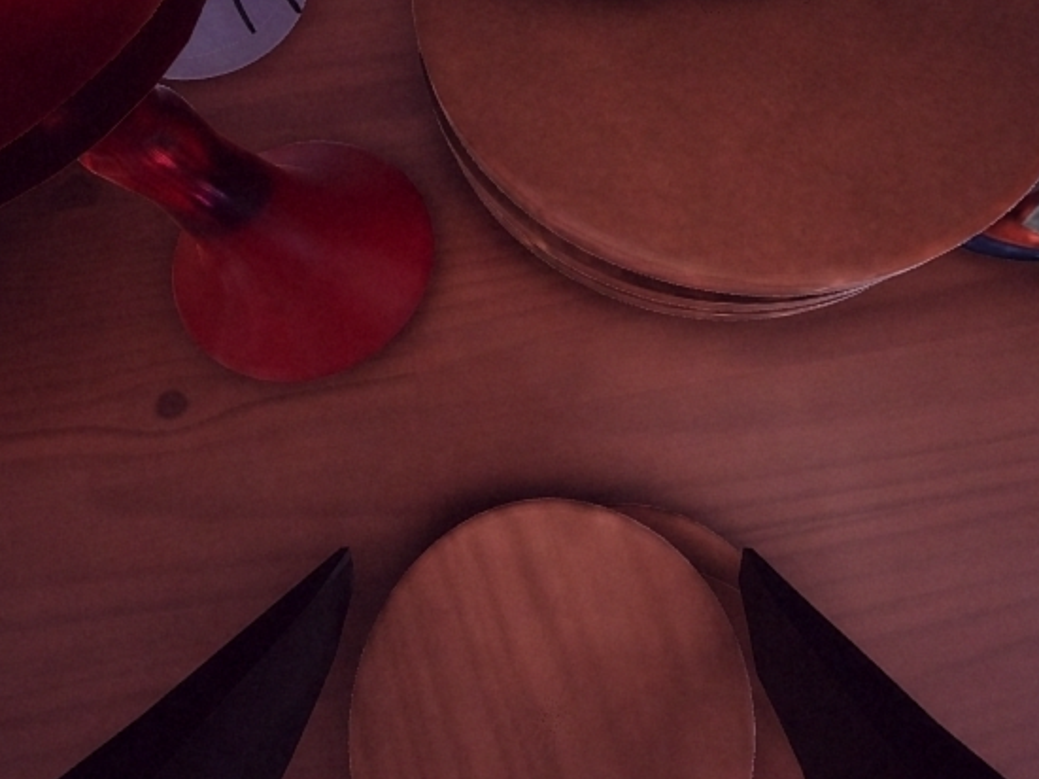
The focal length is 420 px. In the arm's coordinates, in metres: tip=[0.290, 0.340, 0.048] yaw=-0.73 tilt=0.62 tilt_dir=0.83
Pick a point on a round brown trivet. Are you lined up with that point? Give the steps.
Round brown trivet: pixel (715, 70)
Going straight down, the gripper lands at: (548, 562)
Offset right in the image ≈ 0.044 m
Offset up in the image ≈ 0.125 m
Image right, in the arm's axes = (cos(yaw), sin(yaw)) = (cos(-0.73), sin(-0.73)) = (0.745, -0.667)
Image up, in the arm's axes = (-sin(yaw), cos(yaw)) = (0.667, 0.745)
Move = offset right · image right + offset up · image up = 0.044 · (0.745, -0.667) + 0.125 · (0.667, 0.745) = (0.116, 0.064) m
New position = tip + move = (0.290, 0.340) + (0.116, 0.064) = (0.406, 0.404) m
Distance to move = √(0.116² + 0.064²) = 0.132 m
Lined up (within 0.02 m)? 0.132 ≥ 0.02, so no
